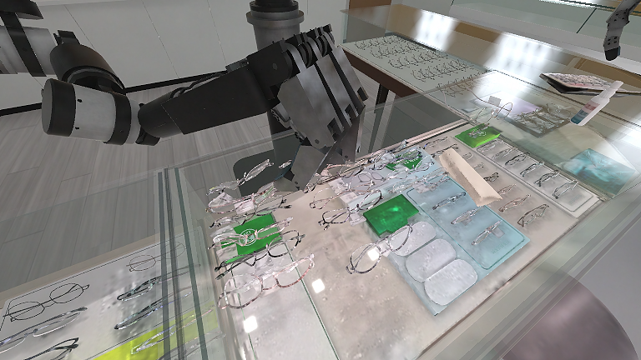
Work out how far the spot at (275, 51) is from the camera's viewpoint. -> It's 5.3 in away.
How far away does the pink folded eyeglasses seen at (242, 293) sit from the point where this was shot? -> The camera is 11.1 in from the pink folded eyeglasses seen at (242, 293).
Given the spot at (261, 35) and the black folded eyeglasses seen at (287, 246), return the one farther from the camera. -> That would be the spot at (261, 35).
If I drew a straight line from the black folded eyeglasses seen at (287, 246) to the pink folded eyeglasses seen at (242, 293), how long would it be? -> Straight line: 3.4 in.
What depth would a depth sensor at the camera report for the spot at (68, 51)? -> The spot at (68, 51) sits about 13.4 in away.
